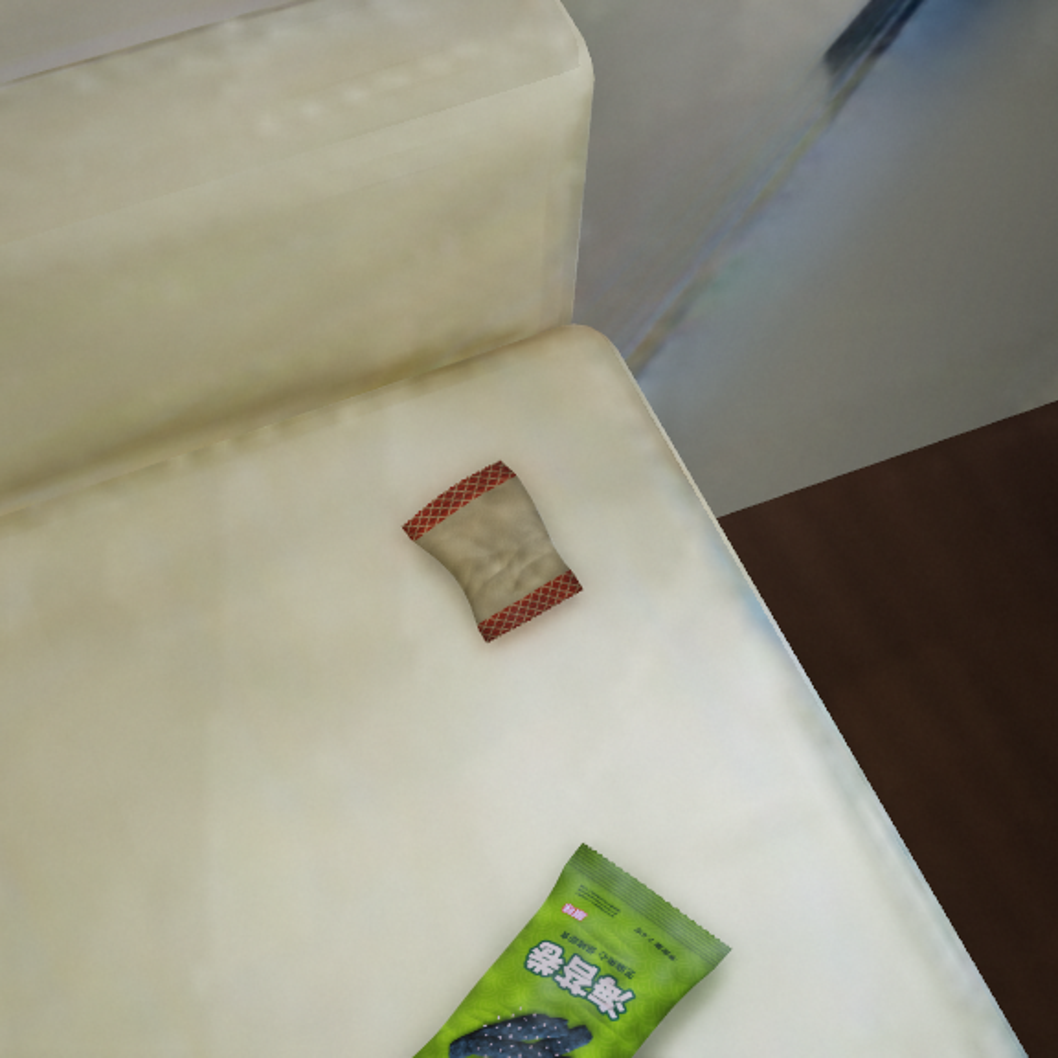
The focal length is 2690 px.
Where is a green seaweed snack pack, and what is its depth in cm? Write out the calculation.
Pixel: (597, 987)
Opposite edges: (505, 949), (635, 1052)
Size in the image = √((635 − 505)² + (1052 − 949)²) = 166 px
Real size ≈ 7.1 cm
Distance from the camera = focal length × real size / size in the image = 2690 × 7.1 / 166 = 115.1 cm
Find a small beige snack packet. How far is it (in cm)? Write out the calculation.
Pixel: (513, 568)
Opposite edges: (450, 487), (536, 616)
Size in the image = √((536 − 450)² + (616 − 487)²) = 155 px
Real size ≈ 7.6 cm
Distance from the camera = focal length × real size / size in the image = 2690 × 7.6 / 155 = 131.9 cm
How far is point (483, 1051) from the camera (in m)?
1.107
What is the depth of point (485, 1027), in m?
1.112
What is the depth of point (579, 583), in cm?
124.8
